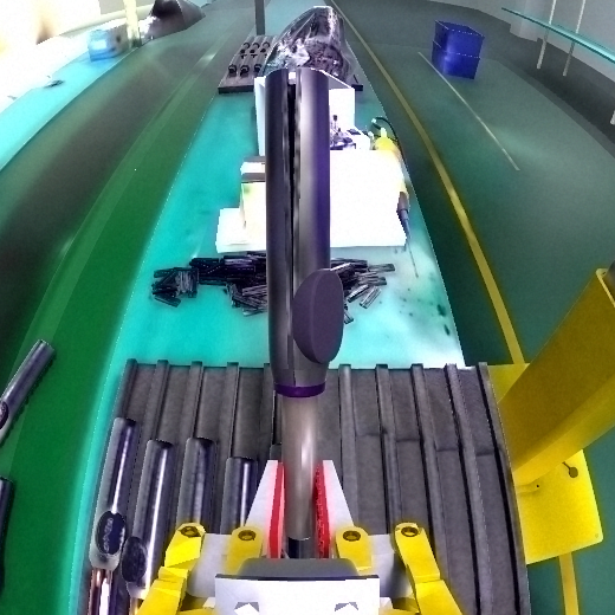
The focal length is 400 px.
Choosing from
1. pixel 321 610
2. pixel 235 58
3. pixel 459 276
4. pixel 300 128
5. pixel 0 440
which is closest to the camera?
pixel 321 610

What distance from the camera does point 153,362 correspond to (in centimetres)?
39.7

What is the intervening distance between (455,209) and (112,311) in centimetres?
175.7

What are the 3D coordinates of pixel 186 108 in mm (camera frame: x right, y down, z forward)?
(-295, -491, 859)

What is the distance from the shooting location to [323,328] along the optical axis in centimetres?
15.6

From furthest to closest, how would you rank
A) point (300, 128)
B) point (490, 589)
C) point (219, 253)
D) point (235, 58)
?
point (235, 58) > point (219, 253) > point (490, 589) > point (300, 128)

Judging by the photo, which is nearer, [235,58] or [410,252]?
[410,252]

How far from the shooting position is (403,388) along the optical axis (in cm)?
37.0

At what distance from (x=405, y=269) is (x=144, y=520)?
40.3 centimetres

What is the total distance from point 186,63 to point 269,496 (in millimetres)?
1440

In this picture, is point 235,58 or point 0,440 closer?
point 0,440

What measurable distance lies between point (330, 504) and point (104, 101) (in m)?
1.229

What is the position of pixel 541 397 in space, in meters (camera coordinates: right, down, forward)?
(0.364, 0.139, 0.532)

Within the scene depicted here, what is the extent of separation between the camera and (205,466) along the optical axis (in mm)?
295

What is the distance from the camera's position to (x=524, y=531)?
662mm

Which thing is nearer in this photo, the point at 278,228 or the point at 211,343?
the point at 278,228

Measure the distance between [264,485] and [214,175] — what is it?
579 millimetres

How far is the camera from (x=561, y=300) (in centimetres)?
145.7

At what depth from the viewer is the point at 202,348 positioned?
410 mm

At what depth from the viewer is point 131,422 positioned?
31.7cm

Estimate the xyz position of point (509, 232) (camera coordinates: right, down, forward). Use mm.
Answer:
(979, -368, 1736)

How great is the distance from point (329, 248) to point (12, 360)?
0.451 metres

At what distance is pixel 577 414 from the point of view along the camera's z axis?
440mm
